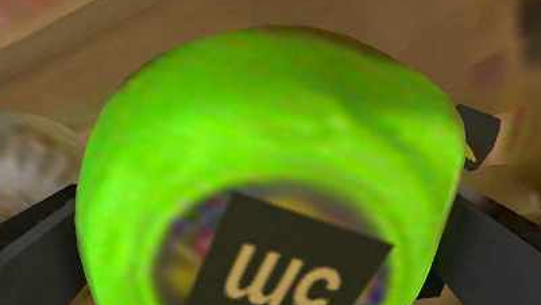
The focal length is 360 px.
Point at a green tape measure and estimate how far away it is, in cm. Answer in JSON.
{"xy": [232, 136], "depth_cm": 5.0}
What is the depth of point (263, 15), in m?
0.071
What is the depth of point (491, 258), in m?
0.053
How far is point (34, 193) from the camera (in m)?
0.074
